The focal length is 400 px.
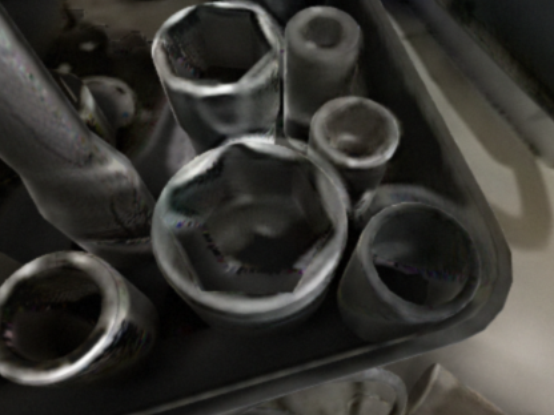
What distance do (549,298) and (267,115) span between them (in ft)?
0.262

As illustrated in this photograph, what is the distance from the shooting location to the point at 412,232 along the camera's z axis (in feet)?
0.246

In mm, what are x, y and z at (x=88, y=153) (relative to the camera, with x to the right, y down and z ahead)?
(-30, -9, 66)

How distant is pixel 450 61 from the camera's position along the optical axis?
0.127 meters

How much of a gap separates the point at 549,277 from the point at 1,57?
11.4cm

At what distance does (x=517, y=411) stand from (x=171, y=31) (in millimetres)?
108

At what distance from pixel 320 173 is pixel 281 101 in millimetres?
46

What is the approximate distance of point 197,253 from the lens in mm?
88

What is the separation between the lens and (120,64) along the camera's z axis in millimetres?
123

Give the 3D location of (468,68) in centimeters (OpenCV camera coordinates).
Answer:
(6.1, -4.5, 12.5)

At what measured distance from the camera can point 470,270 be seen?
0.063m

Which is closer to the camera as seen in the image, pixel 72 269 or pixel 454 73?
pixel 72 269

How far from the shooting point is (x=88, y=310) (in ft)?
0.274

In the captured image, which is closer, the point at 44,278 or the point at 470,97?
the point at 44,278

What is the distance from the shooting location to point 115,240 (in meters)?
0.082

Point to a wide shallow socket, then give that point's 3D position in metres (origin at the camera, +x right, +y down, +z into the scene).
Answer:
(251, 202), at (-0.006, -0.001, 0.093)

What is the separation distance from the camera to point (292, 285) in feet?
0.278
